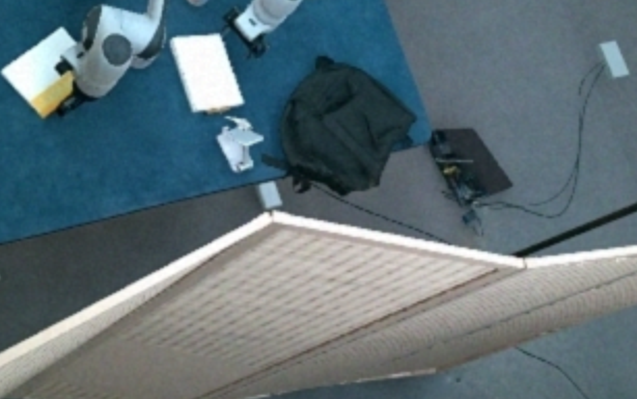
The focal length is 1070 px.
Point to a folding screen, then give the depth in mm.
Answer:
(308, 327), 2320 mm

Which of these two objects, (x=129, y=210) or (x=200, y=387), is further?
(x=200, y=387)

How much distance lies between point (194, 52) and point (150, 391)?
0.942 meters

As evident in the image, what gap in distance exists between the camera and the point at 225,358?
2.600 m

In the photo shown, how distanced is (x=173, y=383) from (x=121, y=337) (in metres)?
0.497

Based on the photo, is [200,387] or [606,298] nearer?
[606,298]

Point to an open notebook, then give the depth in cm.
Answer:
(202, 59), 289.8 cm

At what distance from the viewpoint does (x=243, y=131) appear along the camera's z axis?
2828mm

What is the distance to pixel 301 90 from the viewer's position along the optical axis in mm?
3017

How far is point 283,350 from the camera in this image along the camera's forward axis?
251.6 centimetres

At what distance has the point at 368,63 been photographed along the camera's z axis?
3194mm

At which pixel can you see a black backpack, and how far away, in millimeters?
(362, 127), 3078 millimeters

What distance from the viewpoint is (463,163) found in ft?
13.733

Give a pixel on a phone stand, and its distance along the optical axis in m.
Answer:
[241,140], 2.787 m

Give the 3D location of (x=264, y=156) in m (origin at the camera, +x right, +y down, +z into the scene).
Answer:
(-0.146, -0.115, 2.912)

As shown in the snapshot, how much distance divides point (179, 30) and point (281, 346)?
951mm

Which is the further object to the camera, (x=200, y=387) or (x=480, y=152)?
(x=480, y=152)

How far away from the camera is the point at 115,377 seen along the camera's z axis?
2818mm

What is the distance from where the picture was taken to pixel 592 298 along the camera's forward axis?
2.601 m

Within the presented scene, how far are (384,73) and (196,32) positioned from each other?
1.988 ft

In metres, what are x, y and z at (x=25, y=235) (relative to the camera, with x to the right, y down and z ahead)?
(-0.683, 0.085, 2.534)

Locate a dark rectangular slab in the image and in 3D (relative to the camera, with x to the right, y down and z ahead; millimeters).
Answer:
(461, 142), at (568, -226, 4214)
